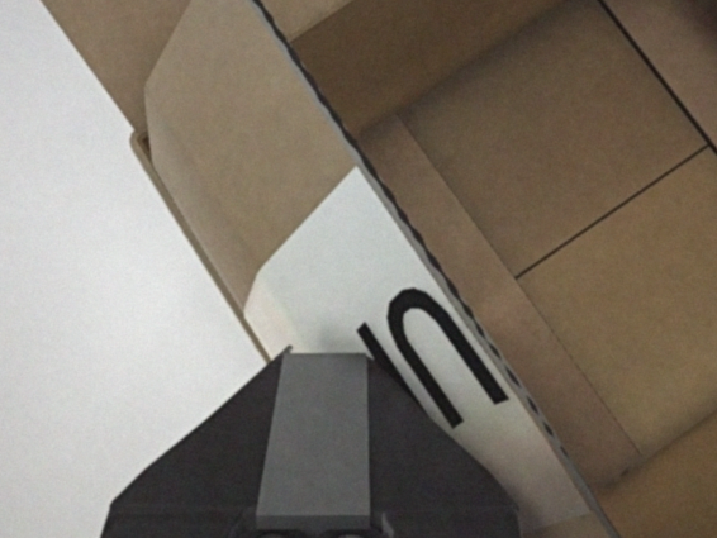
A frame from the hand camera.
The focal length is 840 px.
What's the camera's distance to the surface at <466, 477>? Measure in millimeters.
95mm
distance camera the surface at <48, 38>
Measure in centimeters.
28.2cm
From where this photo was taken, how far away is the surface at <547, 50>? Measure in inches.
10.9in
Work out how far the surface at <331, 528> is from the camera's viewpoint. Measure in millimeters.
89mm
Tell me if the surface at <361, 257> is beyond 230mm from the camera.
nope
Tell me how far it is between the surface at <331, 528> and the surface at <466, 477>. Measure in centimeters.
1.7cm
